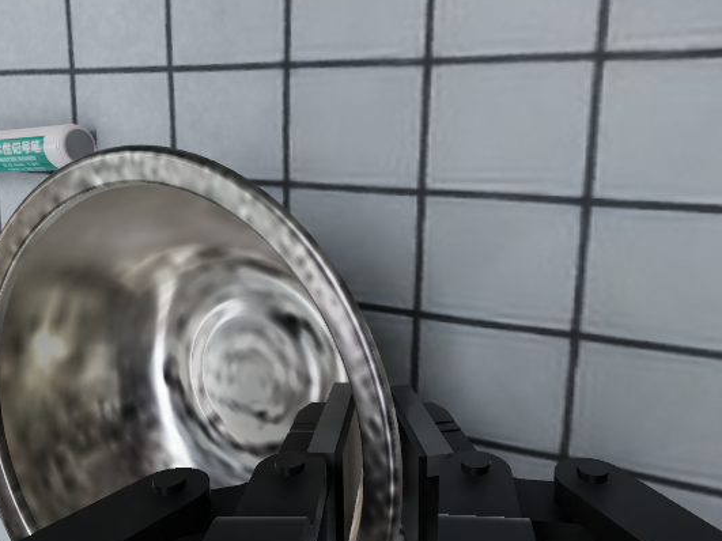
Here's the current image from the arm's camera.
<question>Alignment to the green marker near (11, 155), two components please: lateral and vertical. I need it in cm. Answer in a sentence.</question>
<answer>The gripper is lined up with the green marker near (11, 155) once it moves 14.0 centimeters to the left and 6.5 centimeters up.</answer>
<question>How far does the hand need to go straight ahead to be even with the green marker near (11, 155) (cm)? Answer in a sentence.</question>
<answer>The remaining forward travel before the fingers are even with the green marker near (11, 155) is 9.2 centimeters.</answer>
